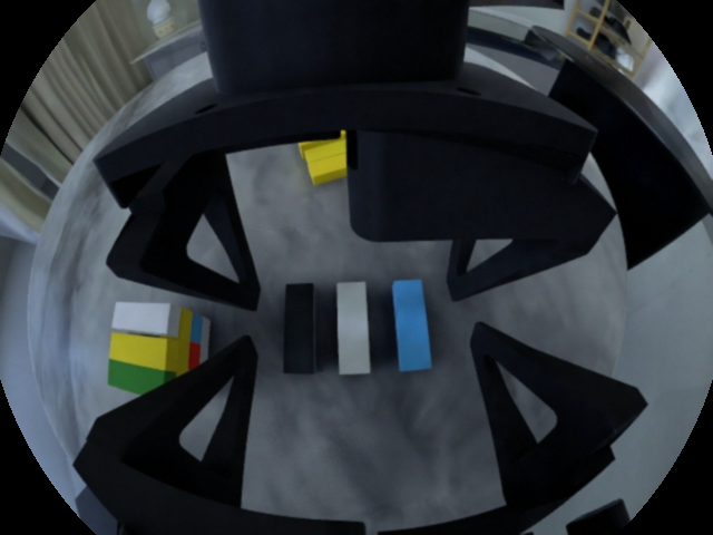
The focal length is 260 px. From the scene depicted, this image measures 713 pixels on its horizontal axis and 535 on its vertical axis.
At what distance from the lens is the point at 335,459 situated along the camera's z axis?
114mm

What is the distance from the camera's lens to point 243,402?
88 millimetres

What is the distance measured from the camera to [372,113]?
30 millimetres

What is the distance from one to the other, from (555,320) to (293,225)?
199mm

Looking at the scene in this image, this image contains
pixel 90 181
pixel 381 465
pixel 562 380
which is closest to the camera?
pixel 562 380

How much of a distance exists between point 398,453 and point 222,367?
0.104 meters

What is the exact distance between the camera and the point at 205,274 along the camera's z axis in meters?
0.080

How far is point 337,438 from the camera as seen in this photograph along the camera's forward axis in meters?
0.120

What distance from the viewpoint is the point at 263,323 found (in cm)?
14.6

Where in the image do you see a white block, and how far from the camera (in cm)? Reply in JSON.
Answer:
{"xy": [168, 318], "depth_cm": 10.5}

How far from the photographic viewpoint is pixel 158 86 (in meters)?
0.332

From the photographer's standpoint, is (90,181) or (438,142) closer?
(438,142)

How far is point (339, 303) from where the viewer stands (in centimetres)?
14.1

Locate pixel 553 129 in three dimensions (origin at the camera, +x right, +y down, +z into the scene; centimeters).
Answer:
(3.2, -2.3, 2.9)

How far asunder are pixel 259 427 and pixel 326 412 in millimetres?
42

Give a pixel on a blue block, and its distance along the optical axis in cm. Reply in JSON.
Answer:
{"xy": [411, 294], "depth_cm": 14.2}

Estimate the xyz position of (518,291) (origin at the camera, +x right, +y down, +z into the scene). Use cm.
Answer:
(11.1, 1.6, 15.2)

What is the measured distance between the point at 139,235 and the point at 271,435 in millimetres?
123

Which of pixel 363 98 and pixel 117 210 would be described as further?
pixel 117 210

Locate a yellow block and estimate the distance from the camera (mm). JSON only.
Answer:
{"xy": [154, 357], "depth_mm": 96}

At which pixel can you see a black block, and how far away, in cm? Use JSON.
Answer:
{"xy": [300, 305], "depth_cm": 14.0}
